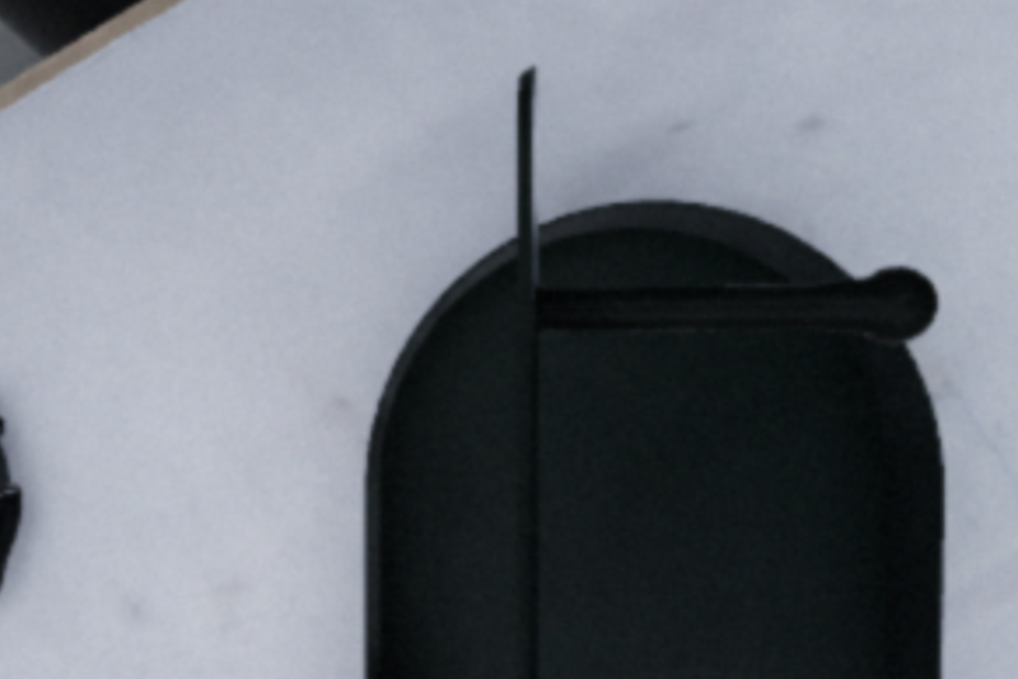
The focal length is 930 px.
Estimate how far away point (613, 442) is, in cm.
28.1
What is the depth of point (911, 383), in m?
0.257
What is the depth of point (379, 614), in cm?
28.2
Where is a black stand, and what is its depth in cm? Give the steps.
Location: (746, 673)
Edge pixels: (364, 622), (941, 622)
Span in pixels = 941 − 364 = 577 px
Actual span ≈ 16.4 cm
Distance = focal length × actual span / span in pixels = 930 × 16.4 / 577 = 26.4 cm
